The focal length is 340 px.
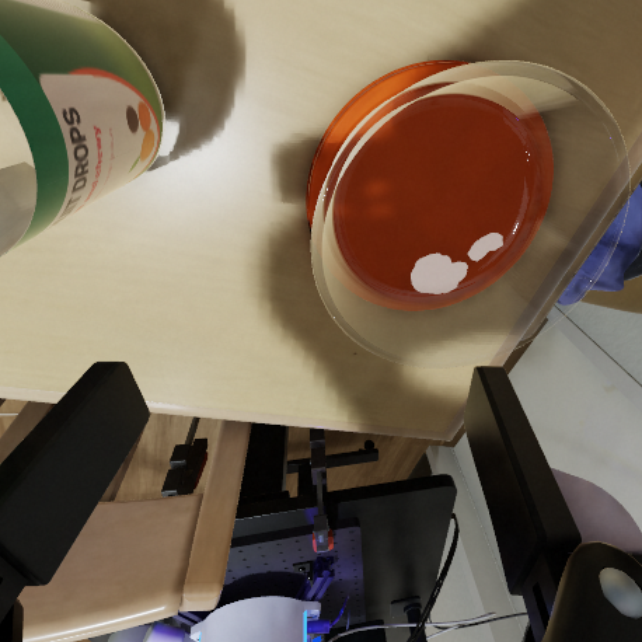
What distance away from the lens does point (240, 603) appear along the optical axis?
54.6 centimetres

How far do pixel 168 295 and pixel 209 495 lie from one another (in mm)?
194

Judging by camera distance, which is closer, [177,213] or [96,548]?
[177,213]

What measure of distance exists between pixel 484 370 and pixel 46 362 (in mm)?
306

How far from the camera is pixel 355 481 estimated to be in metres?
1.873

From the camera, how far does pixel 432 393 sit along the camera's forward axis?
0.319 m

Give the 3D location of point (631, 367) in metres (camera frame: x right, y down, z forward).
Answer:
(0.834, 0.118, 0.836)

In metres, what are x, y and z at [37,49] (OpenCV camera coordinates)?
(-0.080, -0.079, 0.100)

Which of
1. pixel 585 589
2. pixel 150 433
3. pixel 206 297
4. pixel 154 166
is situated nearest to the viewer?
pixel 585 589

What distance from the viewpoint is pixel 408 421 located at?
0.342 metres

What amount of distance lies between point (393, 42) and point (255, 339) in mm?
211

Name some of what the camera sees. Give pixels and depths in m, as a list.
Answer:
- clear bowl (435, 219): 0.200 m

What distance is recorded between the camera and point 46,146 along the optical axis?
10.0cm

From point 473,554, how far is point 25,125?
67.31 inches

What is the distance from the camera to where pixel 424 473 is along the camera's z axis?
1.750 m

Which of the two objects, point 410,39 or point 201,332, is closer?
point 410,39

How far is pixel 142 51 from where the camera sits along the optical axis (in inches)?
6.37

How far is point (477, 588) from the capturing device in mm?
1283
